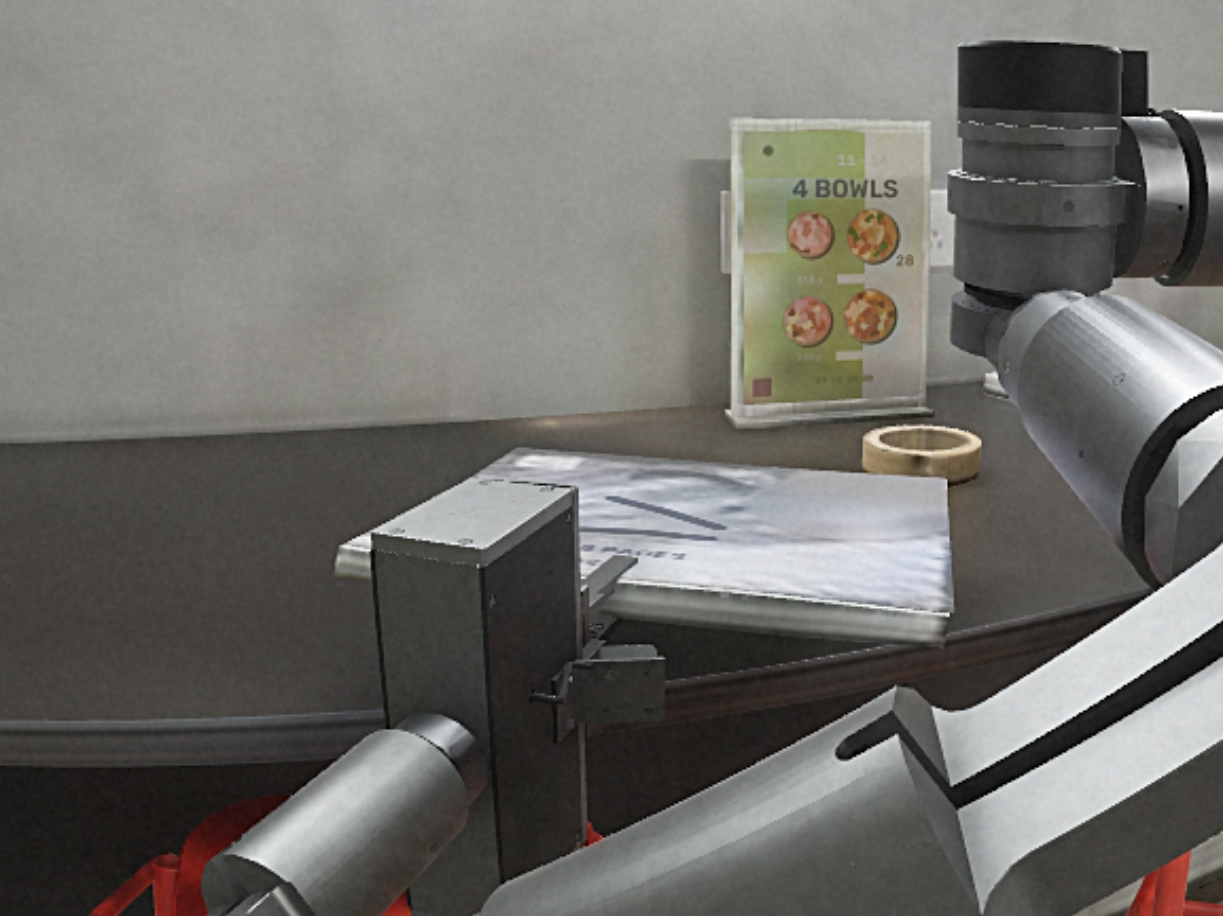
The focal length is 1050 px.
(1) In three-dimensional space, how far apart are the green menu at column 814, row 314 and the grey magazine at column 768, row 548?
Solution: Approximately 56 centimeters.
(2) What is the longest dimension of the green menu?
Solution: Around 31 centimeters, longest side.
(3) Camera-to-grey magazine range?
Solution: 53 centimeters, roughly.
